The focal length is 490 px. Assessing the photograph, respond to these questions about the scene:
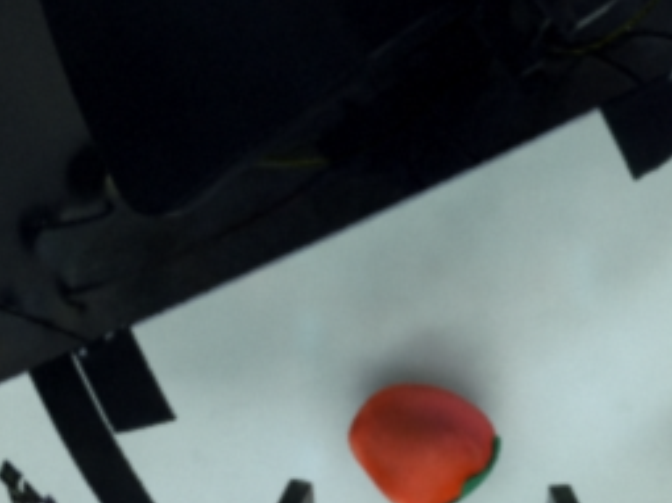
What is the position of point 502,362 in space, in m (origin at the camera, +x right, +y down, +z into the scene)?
(0.067, 0.048, 0.194)

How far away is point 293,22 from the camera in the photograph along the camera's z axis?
0.182m

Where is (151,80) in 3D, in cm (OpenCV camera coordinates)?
(-8.6, -7.1, 20.0)

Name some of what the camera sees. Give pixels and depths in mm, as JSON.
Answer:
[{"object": "toy fruit", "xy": [425, 449], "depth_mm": 161}]

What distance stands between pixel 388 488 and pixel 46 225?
1.301 meters

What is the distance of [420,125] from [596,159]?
2.562 ft

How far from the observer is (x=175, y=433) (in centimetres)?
23.7

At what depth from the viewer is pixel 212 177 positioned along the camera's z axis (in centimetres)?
20.0

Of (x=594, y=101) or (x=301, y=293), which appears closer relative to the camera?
(x=301, y=293)

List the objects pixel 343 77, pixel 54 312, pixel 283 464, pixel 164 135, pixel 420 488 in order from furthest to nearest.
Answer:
1. pixel 54 312
2. pixel 283 464
3. pixel 164 135
4. pixel 343 77
5. pixel 420 488

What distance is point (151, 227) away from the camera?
43.05 inches

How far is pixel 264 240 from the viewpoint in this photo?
1.030 meters

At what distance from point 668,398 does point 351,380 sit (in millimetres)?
143

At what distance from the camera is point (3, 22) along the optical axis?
116.2 cm

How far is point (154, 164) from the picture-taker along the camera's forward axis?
0.673 ft

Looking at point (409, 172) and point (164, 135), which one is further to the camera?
point (409, 172)

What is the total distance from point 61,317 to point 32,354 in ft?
0.679

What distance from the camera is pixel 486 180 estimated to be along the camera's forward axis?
0.606 feet
